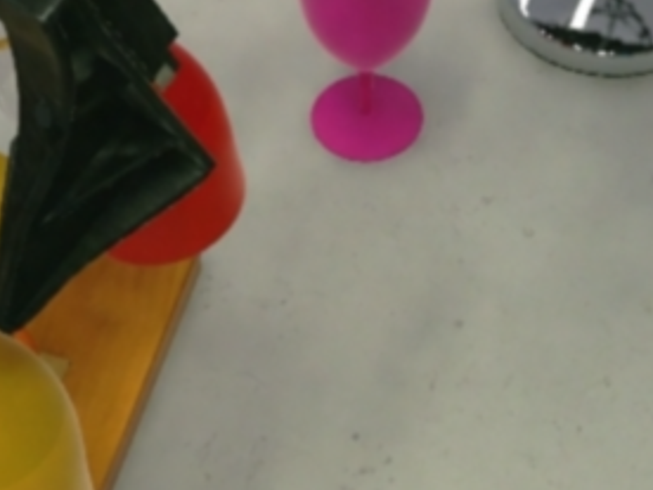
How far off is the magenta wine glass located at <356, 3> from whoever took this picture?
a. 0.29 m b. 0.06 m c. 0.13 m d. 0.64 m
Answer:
d
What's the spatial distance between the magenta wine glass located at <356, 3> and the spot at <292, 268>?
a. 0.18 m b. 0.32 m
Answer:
a
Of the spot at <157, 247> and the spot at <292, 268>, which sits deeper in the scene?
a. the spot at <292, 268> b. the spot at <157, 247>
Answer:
a
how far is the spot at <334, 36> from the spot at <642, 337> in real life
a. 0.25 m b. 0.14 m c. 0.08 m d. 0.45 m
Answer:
a
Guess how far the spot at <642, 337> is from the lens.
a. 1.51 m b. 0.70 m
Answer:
b
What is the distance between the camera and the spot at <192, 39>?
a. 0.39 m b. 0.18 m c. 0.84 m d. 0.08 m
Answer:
c
